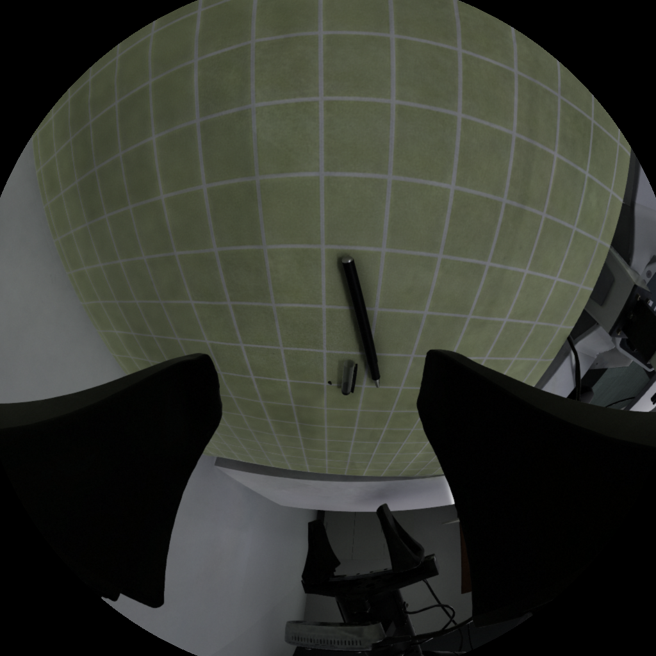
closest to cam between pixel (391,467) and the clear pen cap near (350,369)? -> The clear pen cap near (350,369).
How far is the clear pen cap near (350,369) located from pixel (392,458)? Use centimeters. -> They're about 26 centimeters apart.
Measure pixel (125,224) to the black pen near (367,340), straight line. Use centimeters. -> That's roughly 23 centimeters.
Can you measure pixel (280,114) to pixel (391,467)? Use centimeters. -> Around 52 centimeters, point to point.
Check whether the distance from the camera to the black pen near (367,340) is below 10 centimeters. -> nope
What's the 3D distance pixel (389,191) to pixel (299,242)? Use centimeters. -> ~7 centimeters
